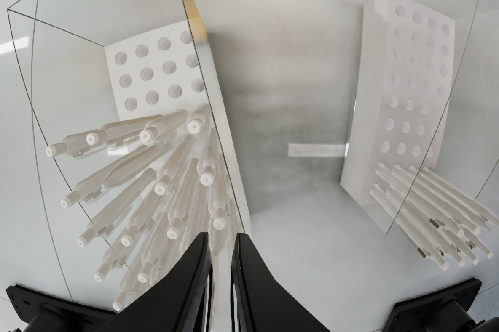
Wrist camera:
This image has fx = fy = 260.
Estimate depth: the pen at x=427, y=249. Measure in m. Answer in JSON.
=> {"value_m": 0.111}
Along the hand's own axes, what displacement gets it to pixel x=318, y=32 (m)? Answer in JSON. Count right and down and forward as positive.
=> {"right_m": 0.083, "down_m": -0.083, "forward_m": 0.160}
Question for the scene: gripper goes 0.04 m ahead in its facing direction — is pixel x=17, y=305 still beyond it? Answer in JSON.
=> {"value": true}
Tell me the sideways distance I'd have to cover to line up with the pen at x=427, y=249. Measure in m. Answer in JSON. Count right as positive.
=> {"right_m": 0.116}
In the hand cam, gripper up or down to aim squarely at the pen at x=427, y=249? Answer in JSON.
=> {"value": "down"}
